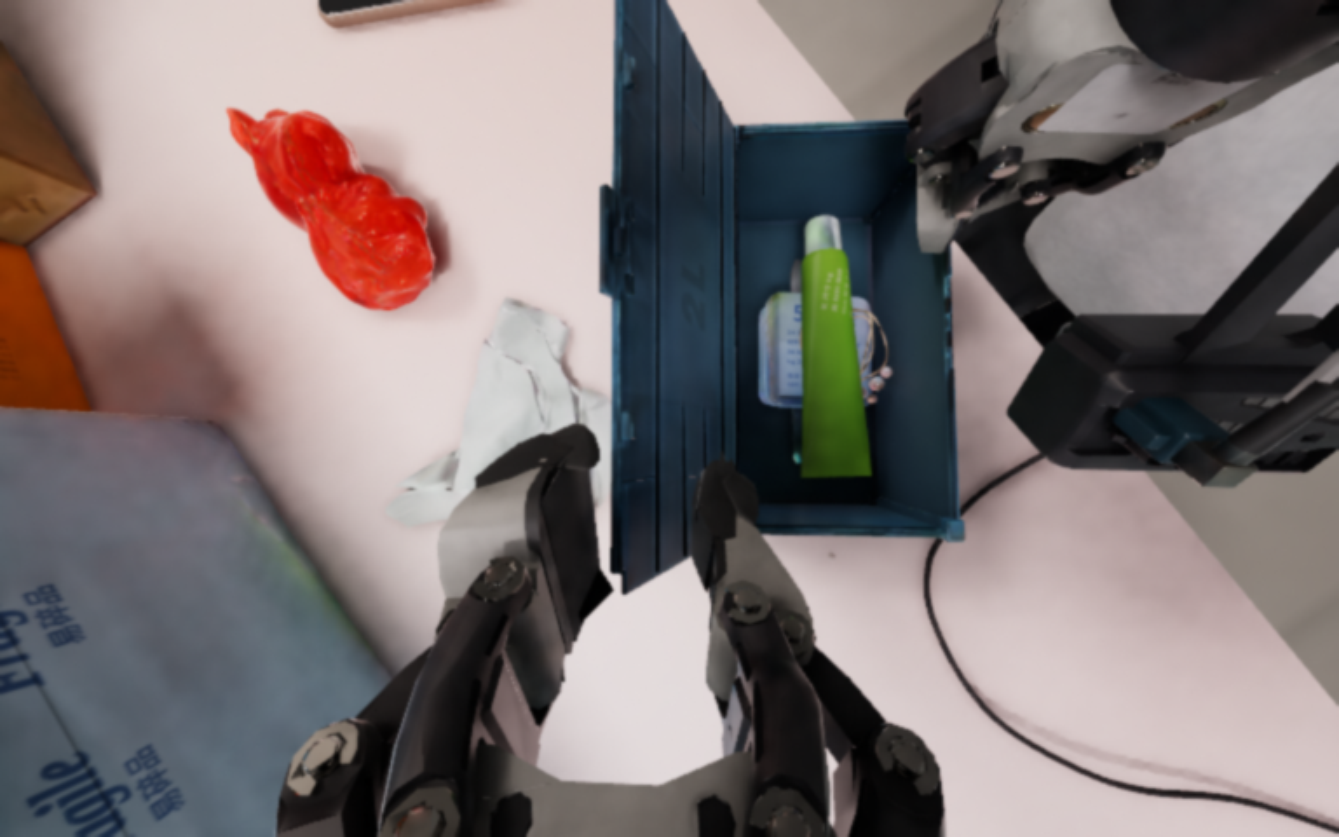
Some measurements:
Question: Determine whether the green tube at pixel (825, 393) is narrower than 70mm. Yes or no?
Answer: yes

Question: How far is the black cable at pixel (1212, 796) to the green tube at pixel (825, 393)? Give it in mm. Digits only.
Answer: 342

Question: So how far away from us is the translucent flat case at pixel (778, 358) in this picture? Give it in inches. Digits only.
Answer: 9.9

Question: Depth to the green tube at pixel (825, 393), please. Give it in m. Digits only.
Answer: 0.241

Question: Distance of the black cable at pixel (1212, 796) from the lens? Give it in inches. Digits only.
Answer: 9.9

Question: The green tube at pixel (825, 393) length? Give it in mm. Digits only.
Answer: 134

